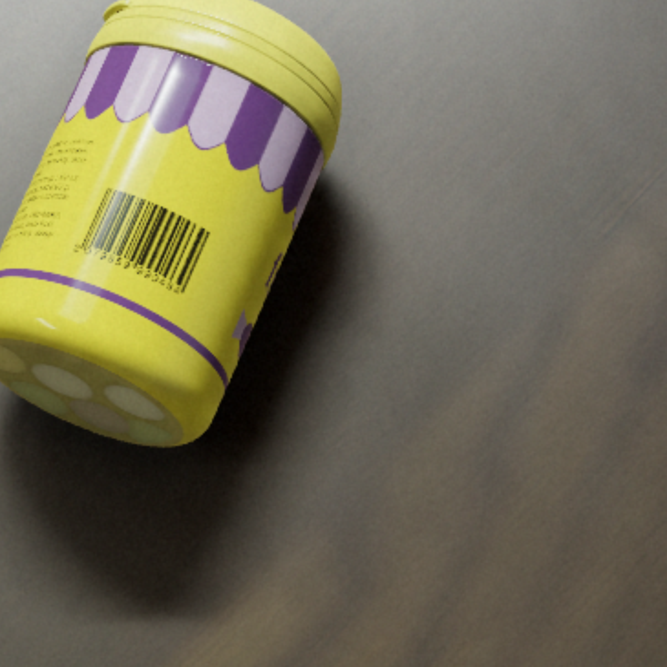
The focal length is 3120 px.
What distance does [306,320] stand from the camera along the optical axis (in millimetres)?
717

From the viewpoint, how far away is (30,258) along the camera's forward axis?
66.3cm

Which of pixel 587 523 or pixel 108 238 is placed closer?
pixel 108 238

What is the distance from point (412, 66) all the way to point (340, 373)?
8.0cm

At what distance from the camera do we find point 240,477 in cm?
70.3

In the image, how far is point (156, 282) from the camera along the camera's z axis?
0.658 metres

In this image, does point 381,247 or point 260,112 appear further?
point 381,247

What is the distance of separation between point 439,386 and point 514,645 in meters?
0.063

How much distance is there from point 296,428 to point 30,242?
0.082 meters

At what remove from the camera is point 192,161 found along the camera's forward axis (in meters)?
0.666

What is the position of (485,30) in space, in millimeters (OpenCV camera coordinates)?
(36, -72, 746)

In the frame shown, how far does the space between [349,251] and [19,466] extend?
0.303 ft

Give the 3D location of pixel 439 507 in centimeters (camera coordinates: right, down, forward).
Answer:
(2.4, 3.9, 70.4)

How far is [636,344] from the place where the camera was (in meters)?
0.720

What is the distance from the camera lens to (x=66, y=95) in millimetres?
733

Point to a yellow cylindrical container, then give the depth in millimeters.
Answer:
[183,254], 661 millimeters

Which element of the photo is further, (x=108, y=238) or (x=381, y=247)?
(x=381, y=247)

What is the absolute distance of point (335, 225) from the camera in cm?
72.6
